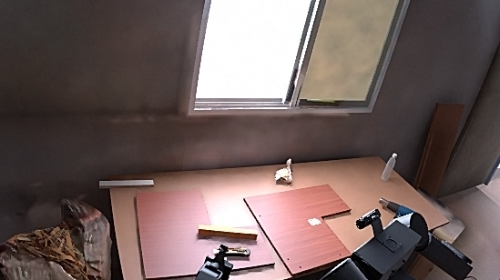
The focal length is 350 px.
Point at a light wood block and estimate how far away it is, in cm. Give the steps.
Pixel: (243, 232)
Endpoints: (198, 229), (257, 235)
Span in the image = sqrt((257 - 198)**2 + (235 - 229)**2) = 59 px
Physical span ~ 26.0 cm
Depth = focal length * physical span / span in the image = 350 * 26.0 / 59 = 154.2 cm
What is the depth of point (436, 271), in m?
2.657
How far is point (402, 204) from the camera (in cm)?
205.1
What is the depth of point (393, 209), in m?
1.916
